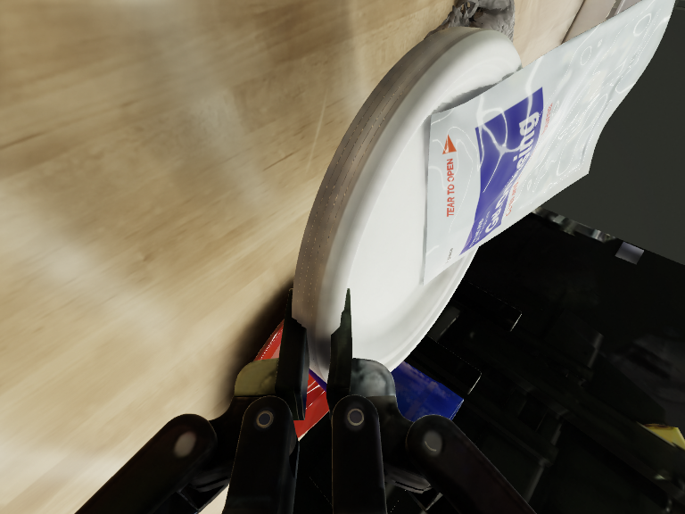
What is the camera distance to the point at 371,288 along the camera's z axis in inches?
6.13

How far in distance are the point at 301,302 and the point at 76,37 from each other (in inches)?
4.81

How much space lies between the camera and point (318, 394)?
0.45 meters

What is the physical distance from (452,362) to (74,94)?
104.5 centimetres

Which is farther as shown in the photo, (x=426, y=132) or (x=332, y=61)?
(x=332, y=61)

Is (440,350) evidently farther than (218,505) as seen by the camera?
Yes

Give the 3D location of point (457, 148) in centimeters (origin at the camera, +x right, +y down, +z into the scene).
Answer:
(4.5, -4.3, 14.1)

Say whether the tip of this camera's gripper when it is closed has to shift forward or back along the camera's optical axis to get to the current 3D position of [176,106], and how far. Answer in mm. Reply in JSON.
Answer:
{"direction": "forward", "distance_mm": 32}

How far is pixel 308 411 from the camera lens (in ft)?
1.45

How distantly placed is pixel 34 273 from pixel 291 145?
0.478 feet

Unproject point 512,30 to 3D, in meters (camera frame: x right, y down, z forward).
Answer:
(0.160, -0.213, 0.339)

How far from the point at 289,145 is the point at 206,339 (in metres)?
0.15

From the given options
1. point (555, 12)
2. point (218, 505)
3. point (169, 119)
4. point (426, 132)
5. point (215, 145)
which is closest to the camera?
point (426, 132)

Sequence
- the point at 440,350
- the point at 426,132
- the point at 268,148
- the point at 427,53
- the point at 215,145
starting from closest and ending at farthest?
the point at 427,53 < the point at 426,132 < the point at 215,145 < the point at 268,148 < the point at 440,350

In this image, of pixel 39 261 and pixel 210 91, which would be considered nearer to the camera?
pixel 39 261

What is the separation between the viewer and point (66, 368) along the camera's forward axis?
7.26 inches

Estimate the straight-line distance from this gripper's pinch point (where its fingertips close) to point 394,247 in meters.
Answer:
0.05

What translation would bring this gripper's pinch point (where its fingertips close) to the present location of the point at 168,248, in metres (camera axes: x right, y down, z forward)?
(-0.087, -0.022, 0.065)

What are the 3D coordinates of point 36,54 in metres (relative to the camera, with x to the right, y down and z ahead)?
(-0.102, -0.067, 0.120)

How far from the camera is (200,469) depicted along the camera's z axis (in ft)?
0.28

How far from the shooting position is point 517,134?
0.15 meters

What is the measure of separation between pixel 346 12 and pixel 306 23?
0.106 ft

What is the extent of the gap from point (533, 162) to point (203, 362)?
0.25 metres

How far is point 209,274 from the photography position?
228 mm

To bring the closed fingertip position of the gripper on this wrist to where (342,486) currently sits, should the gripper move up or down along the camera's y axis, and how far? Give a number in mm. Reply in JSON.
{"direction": "down", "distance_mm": 32}

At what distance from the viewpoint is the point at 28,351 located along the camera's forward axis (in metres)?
0.17

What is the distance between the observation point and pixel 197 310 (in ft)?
0.77
